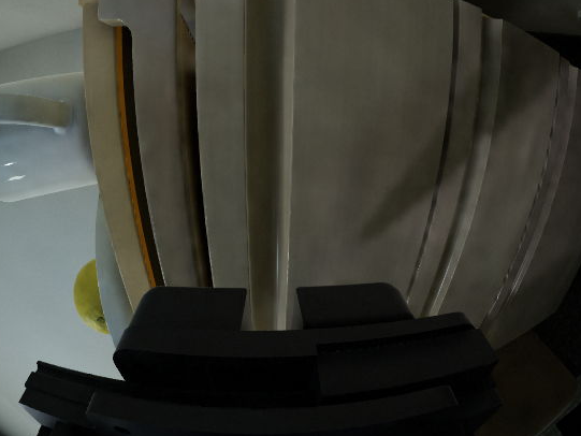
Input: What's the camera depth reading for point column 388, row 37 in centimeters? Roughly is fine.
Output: 12
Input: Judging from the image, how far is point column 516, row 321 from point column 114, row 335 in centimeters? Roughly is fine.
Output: 47
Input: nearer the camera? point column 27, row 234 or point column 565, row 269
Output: point column 565, row 269
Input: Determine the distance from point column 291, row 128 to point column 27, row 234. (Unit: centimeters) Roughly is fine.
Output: 96
